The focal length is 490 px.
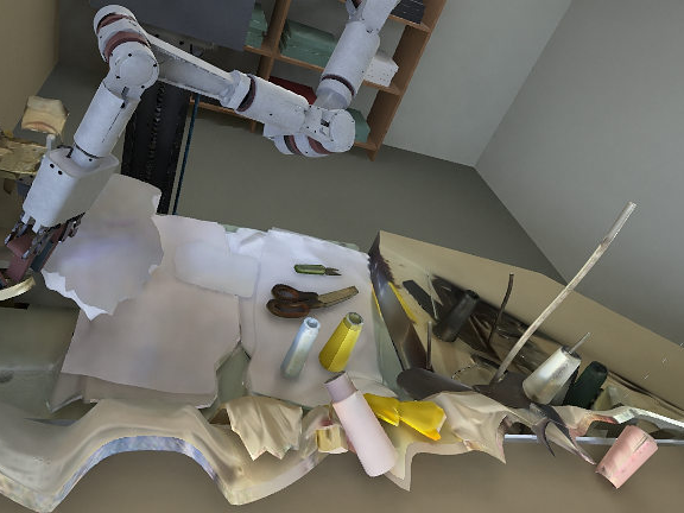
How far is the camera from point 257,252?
1.064 meters

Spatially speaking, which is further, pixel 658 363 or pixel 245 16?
pixel 658 363

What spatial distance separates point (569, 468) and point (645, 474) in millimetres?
154

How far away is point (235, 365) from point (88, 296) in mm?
267

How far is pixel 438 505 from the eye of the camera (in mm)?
627

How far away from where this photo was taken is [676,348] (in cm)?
139.6

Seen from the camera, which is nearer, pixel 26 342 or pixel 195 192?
pixel 26 342

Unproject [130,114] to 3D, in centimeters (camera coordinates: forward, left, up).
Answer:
(51.7, 22.7, 15.2)

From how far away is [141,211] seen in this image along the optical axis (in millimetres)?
906

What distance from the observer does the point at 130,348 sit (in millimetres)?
746

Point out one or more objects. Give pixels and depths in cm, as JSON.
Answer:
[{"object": "beige ring", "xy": [4, 292], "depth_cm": 59.4}, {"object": "white thread cone", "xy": [539, 388], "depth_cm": 90.2}, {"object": "beige cloth", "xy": [274, 426], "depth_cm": 57.6}, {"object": "dark pointed strip", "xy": [540, 425], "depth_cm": 74.6}]

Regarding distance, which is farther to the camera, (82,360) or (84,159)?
(82,360)

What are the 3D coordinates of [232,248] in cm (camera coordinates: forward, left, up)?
(104.8, 23.7, 1.6)

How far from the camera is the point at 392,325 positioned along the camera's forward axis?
111.5 centimetres

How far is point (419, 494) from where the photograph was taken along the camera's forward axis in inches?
24.75

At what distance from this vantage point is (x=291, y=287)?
99.6 centimetres

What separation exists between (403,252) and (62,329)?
79.3 centimetres

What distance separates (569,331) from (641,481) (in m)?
0.500
